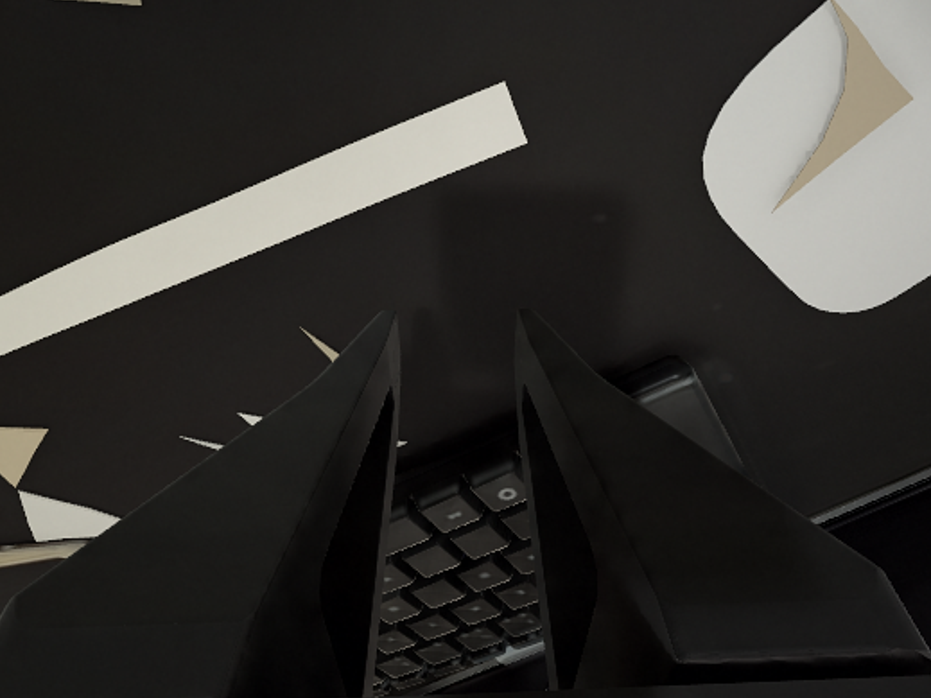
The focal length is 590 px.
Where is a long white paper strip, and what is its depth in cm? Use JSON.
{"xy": [402, 162], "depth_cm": 12.7}
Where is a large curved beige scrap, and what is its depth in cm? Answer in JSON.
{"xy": [863, 104], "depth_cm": 12.5}
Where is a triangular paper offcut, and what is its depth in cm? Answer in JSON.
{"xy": [11, 454], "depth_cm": 17.2}
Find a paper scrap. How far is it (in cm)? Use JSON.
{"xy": [40, 508], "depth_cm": 18.8}
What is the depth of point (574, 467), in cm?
6.9
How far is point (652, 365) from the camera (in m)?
0.166
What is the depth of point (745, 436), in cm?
19.5
